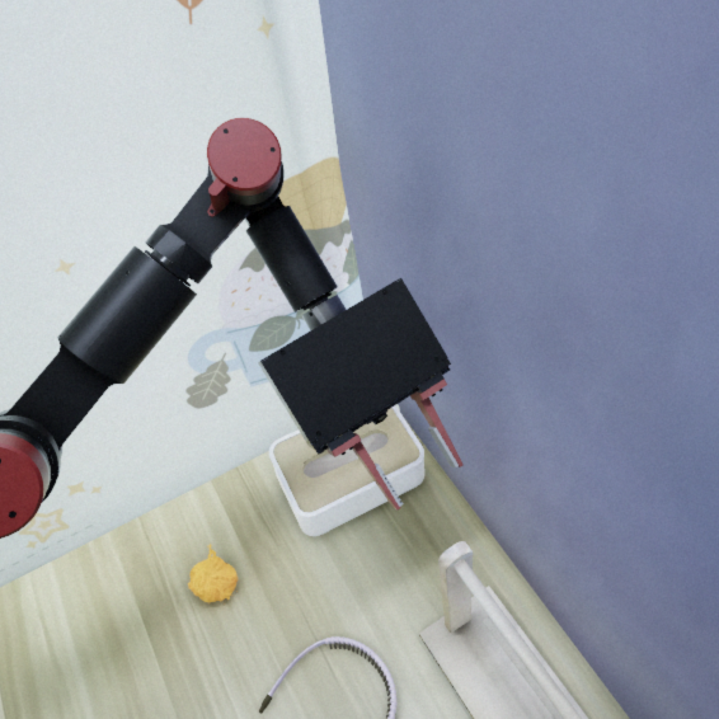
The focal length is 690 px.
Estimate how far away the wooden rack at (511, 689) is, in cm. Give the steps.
Real size ~ 10.3 cm
Opposite edges: (448, 681), (522, 630)
Size in pixels = sqrt((522 - 448)**2 + (681 - 630)**2) = 90 px
Distance from the camera = focal length * real size / size in pixels = 690 * 10.3 / 90 = 79.0 cm
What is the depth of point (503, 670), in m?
0.766
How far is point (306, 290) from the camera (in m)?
0.574
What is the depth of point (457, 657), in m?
0.777
